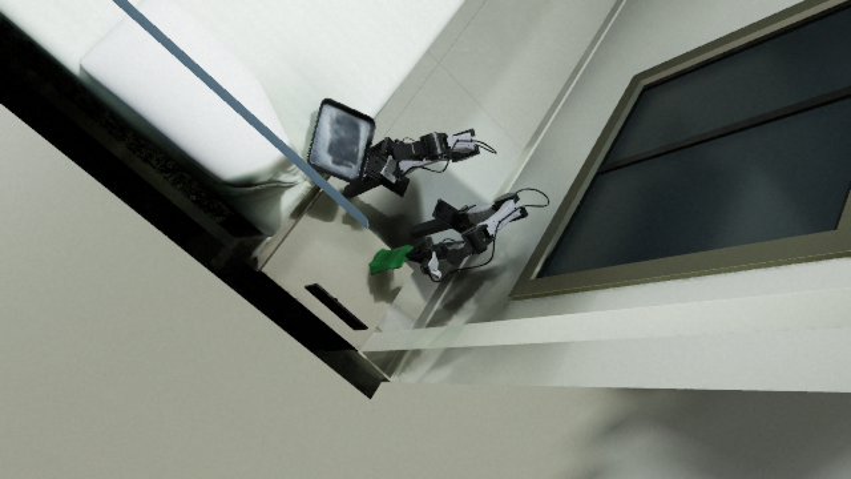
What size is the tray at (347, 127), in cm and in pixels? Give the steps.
Physical size ≈ 20.2 cm
Edge pixels: (312, 134), (368, 148)
Apparent size = √((368 - 312)² + (148 - 134)²) = 58 px
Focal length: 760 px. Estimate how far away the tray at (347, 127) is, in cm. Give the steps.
Distance = focal length · physical size / apparent size = 760 · 20.2 / 58 = 264.7 cm
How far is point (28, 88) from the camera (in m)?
2.338
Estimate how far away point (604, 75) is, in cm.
366.8
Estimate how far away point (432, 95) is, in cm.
351.2
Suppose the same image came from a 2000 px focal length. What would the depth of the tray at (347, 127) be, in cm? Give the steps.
Distance = focal length · physical size / apparent size = 2000 · 20.2 / 58 = 696.6 cm
